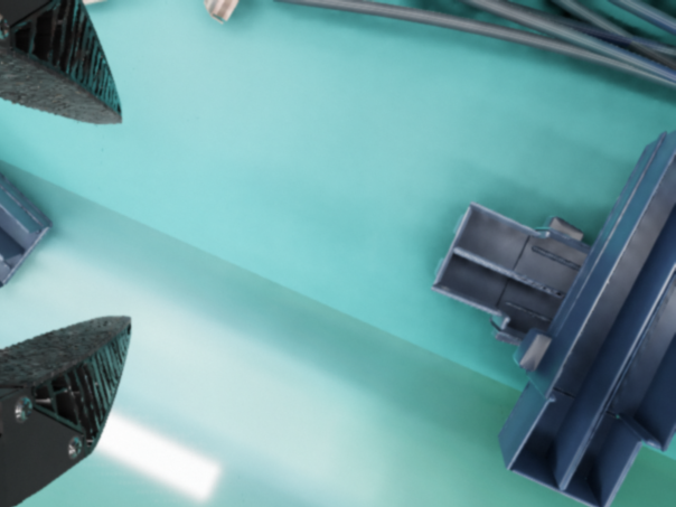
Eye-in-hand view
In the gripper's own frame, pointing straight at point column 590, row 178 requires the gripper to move up.
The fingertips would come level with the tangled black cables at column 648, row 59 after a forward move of 55 mm.
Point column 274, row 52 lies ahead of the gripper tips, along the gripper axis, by 70 mm.
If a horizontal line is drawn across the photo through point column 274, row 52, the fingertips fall below it.
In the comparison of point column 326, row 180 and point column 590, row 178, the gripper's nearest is point column 326, row 180.
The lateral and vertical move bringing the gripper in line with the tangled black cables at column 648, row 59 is 189 mm right and 62 mm up.
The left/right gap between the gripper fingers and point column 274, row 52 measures 39 mm right.
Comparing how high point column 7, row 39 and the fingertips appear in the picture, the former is higher.
